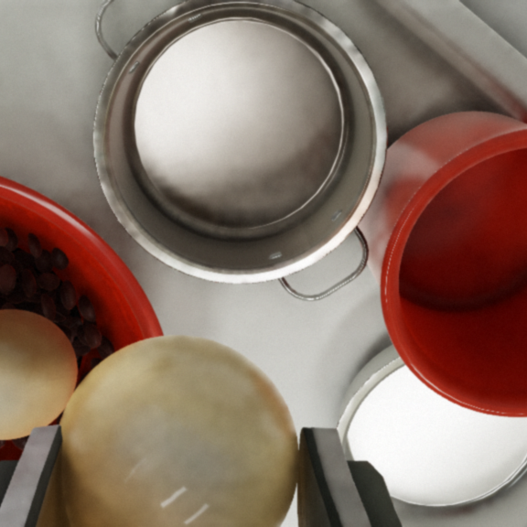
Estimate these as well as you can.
Robot: what's my move to the small steel pot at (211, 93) in my own frame, on all axes? In centimetres, please. No need to be exact. Answer: right by 0cm, up by 5cm, forward by 17cm
